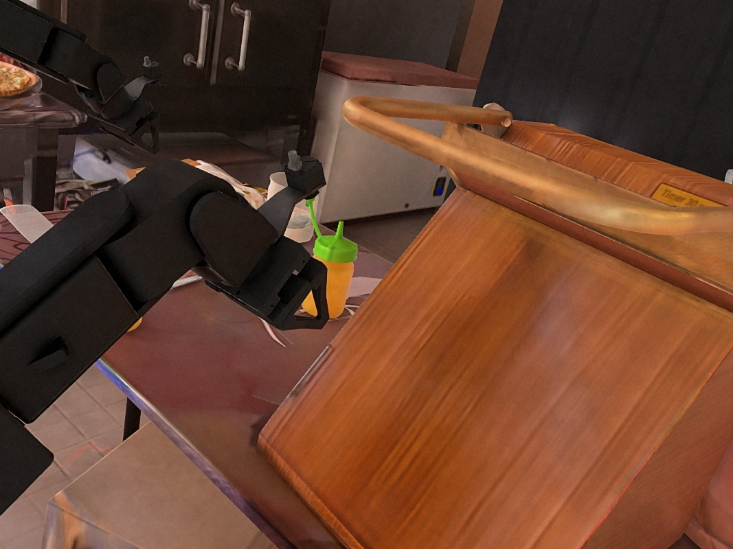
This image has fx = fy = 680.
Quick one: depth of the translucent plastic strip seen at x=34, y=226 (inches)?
40.0 in
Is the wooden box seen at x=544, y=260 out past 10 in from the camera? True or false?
true
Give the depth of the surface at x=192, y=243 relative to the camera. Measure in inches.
19.4 in
